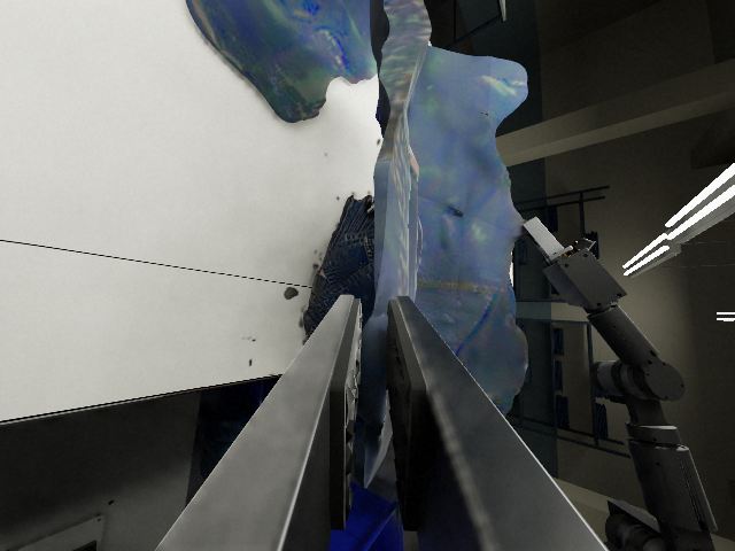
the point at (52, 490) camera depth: 579 mm
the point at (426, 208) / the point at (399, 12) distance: 299 mm
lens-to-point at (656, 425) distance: 398 mm
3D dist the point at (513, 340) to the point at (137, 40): 689 mm
